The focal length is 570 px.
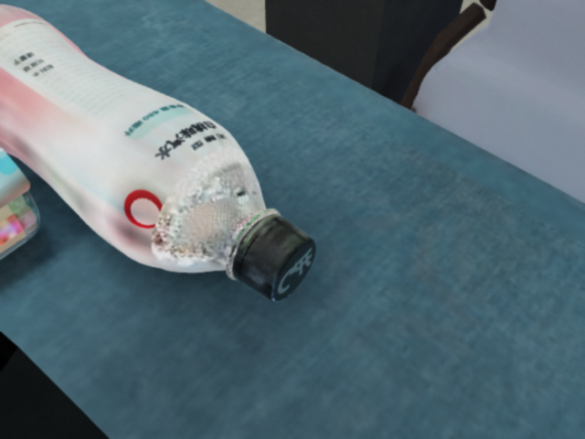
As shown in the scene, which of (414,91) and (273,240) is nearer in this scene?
(273,240)

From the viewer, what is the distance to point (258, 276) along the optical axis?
0.210 m

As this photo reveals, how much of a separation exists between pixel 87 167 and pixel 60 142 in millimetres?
20

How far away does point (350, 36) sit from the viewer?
1.678 feet

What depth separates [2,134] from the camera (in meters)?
0.256

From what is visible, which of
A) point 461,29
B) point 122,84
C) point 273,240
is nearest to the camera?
point 273,240

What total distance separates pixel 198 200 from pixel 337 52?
36.4 centimetres

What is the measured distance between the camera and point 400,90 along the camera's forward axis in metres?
0.581

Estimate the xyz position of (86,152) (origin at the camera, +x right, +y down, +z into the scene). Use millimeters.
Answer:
(-80, -26, 221)

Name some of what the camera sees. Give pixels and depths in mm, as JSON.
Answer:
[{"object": "plastic bottle", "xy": [108, 176], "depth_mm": 216}]

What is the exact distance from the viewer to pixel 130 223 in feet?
0.707

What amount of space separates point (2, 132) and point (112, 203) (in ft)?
0.261

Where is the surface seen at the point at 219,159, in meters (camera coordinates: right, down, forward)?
(-0.028, -0.023, 0.220)

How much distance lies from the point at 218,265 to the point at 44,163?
3.43 inches

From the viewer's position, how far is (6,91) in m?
0.248

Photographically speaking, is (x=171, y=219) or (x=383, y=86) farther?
(x=383, y=86)

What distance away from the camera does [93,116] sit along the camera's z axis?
226mm

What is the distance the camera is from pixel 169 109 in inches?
9.00
